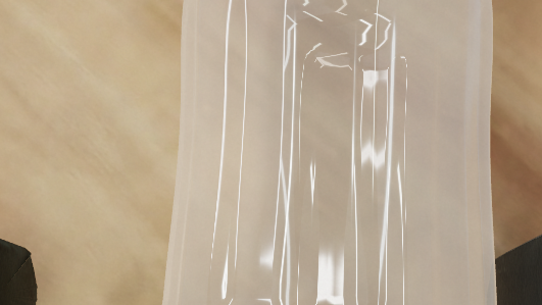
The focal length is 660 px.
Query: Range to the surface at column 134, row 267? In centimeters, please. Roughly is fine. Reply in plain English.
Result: The scene depth at the surface at column 134, row 267 is 16 centimeters.
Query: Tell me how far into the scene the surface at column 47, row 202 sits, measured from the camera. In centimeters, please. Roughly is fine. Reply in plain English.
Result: The depth of the surface at column 47, row 202 is 17 centimeters.
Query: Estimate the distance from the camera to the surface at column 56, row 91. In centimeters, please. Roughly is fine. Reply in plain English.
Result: In camera coordinates, the surface at column 56, row 91 has a depth of 17 centimeters.
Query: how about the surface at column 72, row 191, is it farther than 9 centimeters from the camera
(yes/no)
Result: Yes
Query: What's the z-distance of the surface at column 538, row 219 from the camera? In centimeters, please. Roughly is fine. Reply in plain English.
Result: From the viewpoint of this photo, the surface at column 538, row 219 is 15 centimeters away.
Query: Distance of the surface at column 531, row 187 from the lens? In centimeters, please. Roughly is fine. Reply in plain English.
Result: In camera coordinates, the surface at column 531, row 187 has a depth of 15 centimeters.
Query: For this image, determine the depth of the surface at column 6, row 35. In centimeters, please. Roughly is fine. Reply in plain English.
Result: As far as I can tell, the surface at column 6, row 35 is 18 centimeters from the camera.
